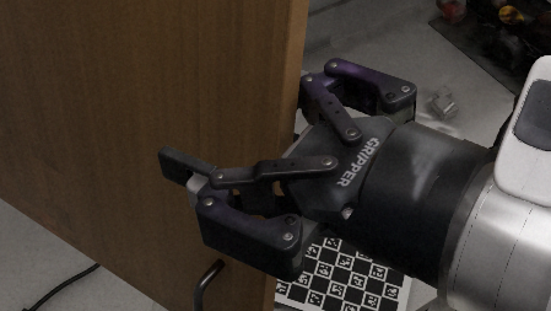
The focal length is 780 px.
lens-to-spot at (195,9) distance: 43.9 cm
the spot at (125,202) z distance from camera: 64.1 cm
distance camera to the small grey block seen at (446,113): 160.1 cm
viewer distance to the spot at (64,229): 75.4 cm
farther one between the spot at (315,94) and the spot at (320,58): The spot at (320,58)
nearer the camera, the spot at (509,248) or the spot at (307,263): The spot at (509,248)
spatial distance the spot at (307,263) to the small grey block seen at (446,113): 47.6 cm
